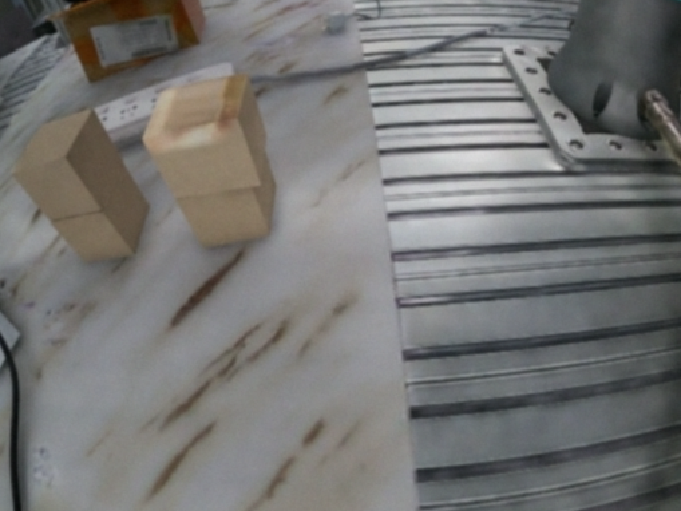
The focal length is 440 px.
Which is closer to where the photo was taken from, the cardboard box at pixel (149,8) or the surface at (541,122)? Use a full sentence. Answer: Between the surface at (541,122) and the cardboard box at pixel (149,8), the nearer to the camera turns out to be the surface at (541,122).
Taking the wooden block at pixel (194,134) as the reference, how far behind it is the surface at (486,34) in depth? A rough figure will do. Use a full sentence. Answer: Along the optical axis, the surface at (486,34) is offset behind the wooden block at pixel (194,134) by 27 cm.
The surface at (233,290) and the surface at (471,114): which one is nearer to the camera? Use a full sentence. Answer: The nearer to the camera, of the surface at (233,290) and the surface at (471,114), is the surface at (233,290).
